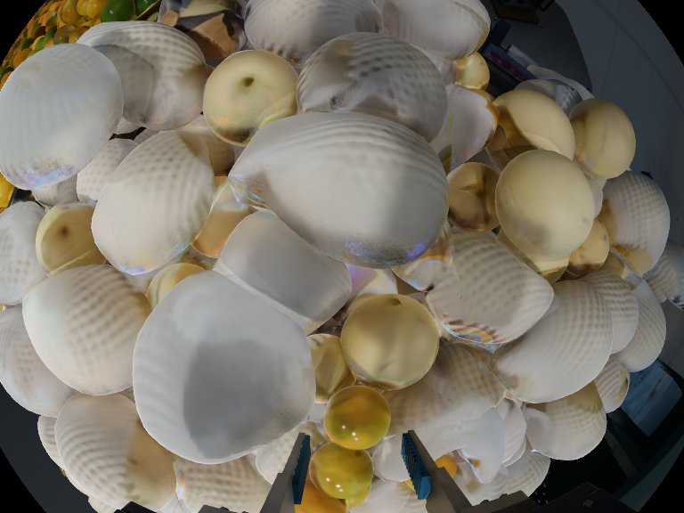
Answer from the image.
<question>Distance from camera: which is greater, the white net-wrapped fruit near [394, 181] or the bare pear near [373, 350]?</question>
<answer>bare pear</answer>
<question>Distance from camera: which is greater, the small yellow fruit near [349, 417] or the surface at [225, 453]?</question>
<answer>small yellow fruit near [349, 417]</answer>
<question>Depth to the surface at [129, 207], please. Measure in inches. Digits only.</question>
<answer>4.7</answer>
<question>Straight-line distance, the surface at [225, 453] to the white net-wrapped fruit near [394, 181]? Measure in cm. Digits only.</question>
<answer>14.5</answer>
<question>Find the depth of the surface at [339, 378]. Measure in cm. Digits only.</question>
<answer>18.2</answer>
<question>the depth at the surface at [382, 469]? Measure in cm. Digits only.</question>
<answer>15.7</answer>
